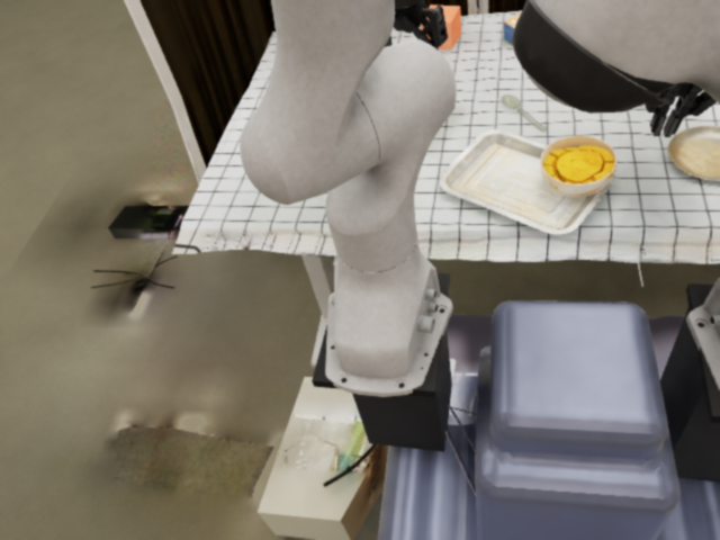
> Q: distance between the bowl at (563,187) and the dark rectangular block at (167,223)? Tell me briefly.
Best guess: 5.1 ft.
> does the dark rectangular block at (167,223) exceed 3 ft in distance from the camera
yes
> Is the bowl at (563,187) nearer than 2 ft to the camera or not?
no
